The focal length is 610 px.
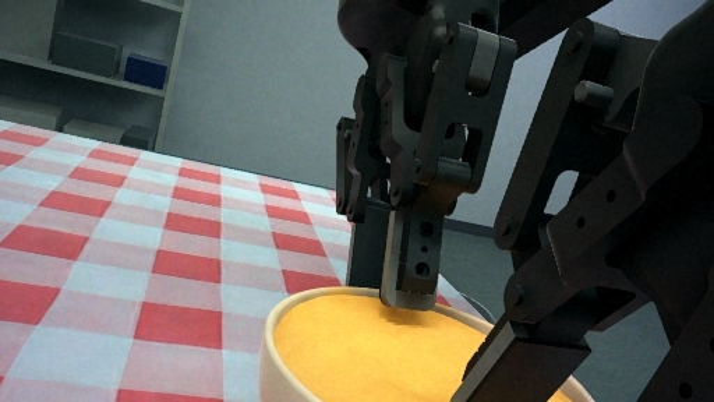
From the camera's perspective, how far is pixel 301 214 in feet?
1.844

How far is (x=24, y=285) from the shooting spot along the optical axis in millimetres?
294

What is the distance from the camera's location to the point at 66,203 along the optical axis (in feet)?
1.385

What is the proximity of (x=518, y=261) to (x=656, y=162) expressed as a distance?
58 millimetres

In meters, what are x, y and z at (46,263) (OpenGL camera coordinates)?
(-0.166, -0.033, -0.325)

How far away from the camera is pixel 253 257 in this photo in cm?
41.7

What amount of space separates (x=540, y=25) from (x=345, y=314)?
0.180 m

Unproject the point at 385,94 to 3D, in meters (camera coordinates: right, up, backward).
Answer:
(0.012, 0.045, -0.258)

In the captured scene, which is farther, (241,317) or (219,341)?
(241,317)

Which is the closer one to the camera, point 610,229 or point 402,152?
point 610,229

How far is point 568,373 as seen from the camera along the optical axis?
0.513ft

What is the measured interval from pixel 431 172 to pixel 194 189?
0.368 m

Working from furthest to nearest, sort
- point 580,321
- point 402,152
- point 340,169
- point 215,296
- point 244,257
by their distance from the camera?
point 244,257 > point 215,296 > point 340,169 > point 402,152 > point 580,321

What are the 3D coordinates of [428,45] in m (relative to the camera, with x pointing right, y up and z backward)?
(0.029, 0.062, -0.242)

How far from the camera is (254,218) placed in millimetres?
507

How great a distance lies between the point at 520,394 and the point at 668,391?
0.067 m

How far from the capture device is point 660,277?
109 mm

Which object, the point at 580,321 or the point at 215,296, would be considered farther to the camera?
the point at 215,296

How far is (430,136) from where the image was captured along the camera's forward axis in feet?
0.724

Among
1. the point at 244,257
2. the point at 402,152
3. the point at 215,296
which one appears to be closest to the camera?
the point at 402,152

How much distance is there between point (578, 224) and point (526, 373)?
49 mm

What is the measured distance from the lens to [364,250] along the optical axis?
279mm

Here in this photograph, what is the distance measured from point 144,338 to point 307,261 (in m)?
0.173
